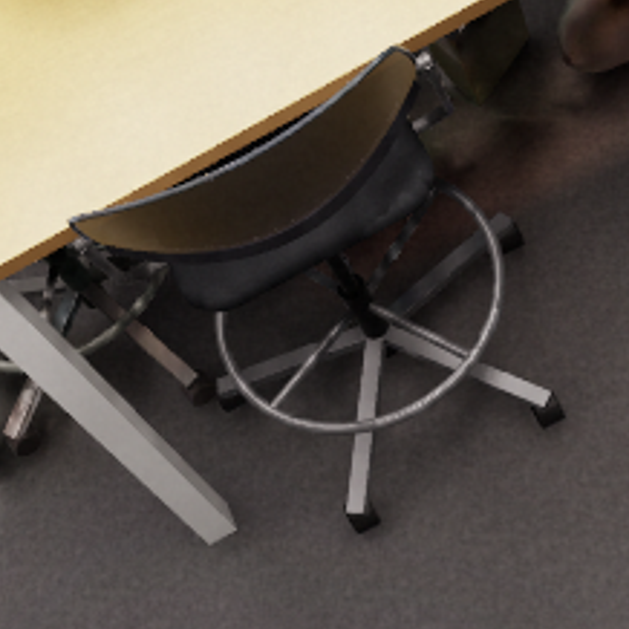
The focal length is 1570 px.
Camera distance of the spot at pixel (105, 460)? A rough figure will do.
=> 308 cm from the camera.
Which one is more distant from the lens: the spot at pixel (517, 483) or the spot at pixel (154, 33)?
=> The spot at pixel (517, 483), by depth.
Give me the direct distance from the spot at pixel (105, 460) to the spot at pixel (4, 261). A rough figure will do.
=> They're about 105 cm apart.
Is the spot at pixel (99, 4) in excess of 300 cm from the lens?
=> No
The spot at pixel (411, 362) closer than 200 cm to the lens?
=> No
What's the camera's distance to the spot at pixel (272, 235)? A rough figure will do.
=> Roughly 209 cm from the viewpoint.
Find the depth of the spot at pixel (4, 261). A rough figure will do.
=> I'd estimate 209 cm.
